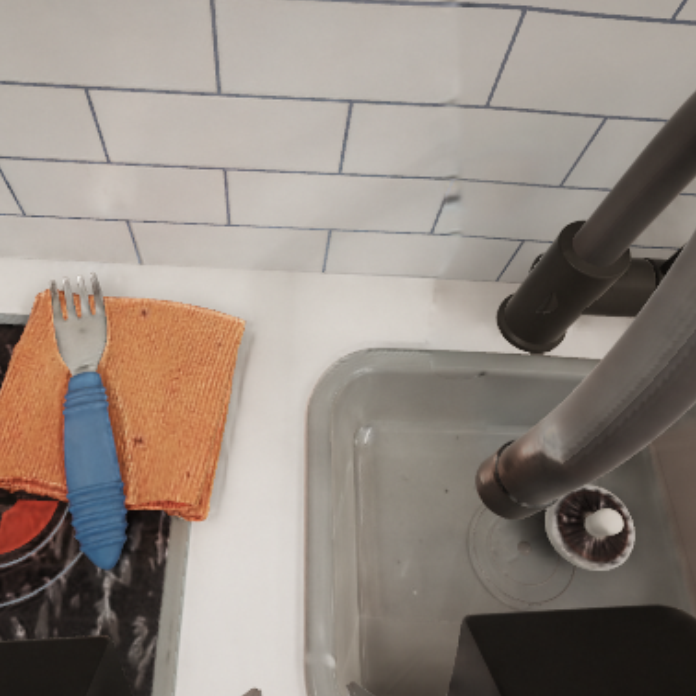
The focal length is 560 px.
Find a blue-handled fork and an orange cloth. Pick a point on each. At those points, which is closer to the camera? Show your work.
Blue-handled fork: at (104, 512), depth: about 22.8 cm
Orange cloth: at (159, 406), depth: about 25.7 cm
Comparison: 22.8 < 25.7
Closer: blue-handled fork
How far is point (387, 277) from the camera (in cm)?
31.3
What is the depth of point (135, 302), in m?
0.282
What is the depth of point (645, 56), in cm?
19.4
